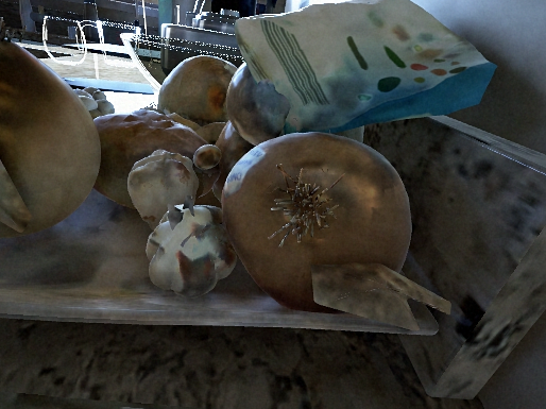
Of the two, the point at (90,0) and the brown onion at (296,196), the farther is the point at (90,0).
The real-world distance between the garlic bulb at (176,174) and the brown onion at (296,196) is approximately 8.3 cm.
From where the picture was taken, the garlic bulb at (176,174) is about 16.1 cm away.
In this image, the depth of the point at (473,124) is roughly 15.5 cm.
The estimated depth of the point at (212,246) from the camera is 12.7 cm.
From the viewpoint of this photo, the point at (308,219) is 10.8 cm away.
